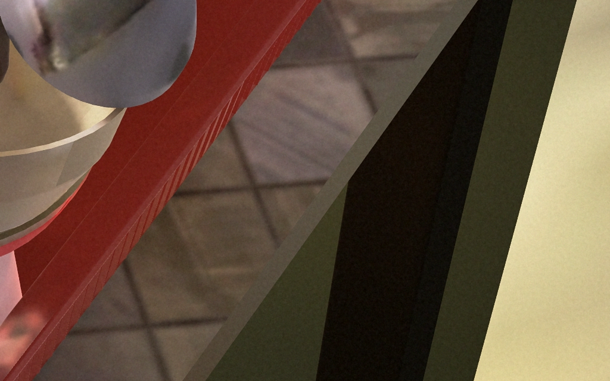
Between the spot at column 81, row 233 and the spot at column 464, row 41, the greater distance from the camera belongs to the spot at column 464, row 41.
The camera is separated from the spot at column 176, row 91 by 1.07 metres.
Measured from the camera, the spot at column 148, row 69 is 0.78 metres away.
